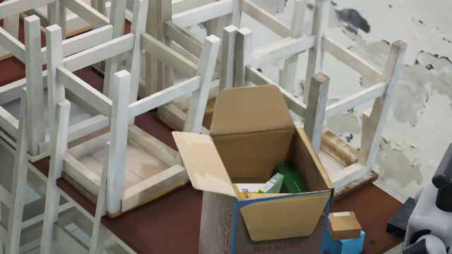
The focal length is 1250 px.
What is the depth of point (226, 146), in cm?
340.3
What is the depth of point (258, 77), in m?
3.713
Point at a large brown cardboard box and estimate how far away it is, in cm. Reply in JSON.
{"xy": [268, 126], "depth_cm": 340.7}
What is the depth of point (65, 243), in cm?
393.3
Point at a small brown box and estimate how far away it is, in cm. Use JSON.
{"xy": [344, 221], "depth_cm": 360.7}
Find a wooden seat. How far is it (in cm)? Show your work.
Pixel: (135, 169)
Endpoints: (129, 210), (133, 5)
Apparent span = √((133 − 129)² + (210 − 5)²) = 205 px
Actual span ≈ 62.7 cm
Depth = focal length × actual span / apparent span = 1250 × 62.7 / 205 = 382.3 cm
